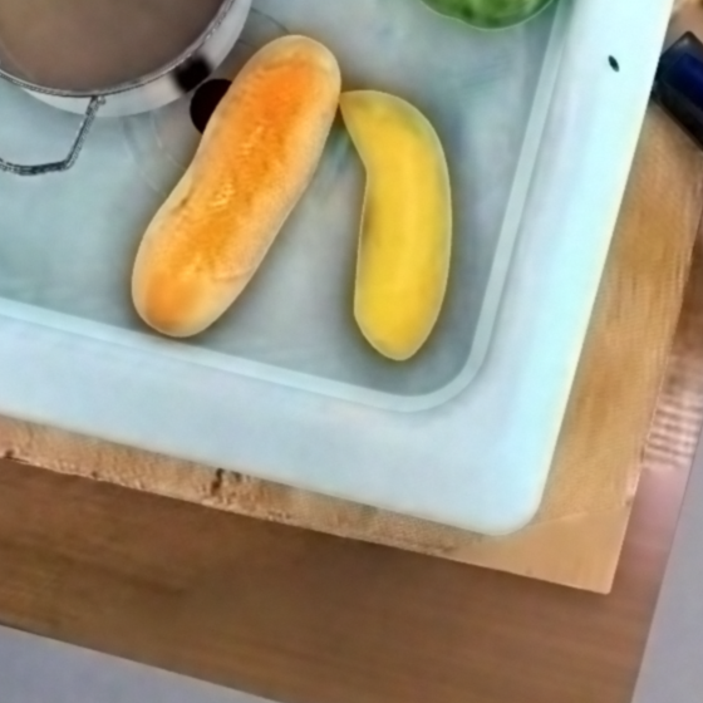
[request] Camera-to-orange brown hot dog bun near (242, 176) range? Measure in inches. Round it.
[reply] 27 inches
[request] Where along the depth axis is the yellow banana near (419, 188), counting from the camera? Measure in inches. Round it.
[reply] 27 inches
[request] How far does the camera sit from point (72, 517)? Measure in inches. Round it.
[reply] 30 inches
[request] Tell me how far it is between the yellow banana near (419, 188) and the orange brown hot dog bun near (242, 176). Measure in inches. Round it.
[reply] 2 inches
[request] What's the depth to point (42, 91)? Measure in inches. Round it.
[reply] 26 inches
